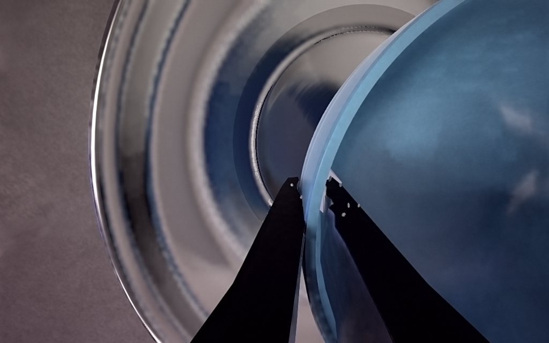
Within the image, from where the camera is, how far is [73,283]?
0.240 metres

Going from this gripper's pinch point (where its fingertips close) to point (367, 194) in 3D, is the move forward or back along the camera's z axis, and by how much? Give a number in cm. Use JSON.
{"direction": "forward", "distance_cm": 3.7}

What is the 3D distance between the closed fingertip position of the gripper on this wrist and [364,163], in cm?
4.2

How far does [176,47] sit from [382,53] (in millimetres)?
73

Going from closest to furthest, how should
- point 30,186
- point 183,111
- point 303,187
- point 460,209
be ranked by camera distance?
point 303,187
point 460,209
point 183,111
point 30,186

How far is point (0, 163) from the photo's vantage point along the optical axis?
8.51 inches

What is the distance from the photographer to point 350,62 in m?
0.185

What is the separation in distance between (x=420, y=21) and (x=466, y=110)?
0.075 m

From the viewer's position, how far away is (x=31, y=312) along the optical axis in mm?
240

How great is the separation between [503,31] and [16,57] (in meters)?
0.251

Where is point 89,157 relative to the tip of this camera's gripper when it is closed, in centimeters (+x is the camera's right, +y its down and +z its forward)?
(-6.4, -1.0, 0.9)

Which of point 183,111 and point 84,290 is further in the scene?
point 84,290

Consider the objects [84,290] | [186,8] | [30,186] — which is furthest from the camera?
[84,290]

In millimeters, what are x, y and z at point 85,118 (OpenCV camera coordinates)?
(-123, -35, 218)

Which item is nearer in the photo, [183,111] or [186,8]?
[186,8]

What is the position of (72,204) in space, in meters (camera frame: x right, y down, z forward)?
(-0.138, 0.023, 0.228)

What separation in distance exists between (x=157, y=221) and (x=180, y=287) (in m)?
0.027

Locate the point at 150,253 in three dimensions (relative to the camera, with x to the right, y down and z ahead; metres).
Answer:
(-0.044, 0.029, 0.117)

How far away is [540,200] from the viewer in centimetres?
12.7

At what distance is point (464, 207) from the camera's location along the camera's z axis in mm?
135

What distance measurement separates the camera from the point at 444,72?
0.115 m

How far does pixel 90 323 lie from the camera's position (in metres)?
0.248

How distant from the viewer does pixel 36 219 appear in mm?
227

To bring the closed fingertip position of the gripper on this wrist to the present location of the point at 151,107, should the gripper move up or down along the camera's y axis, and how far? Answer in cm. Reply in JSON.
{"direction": "up", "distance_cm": 2.7}

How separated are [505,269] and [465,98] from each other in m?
0.067

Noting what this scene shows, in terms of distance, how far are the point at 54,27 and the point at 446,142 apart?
0.749ft
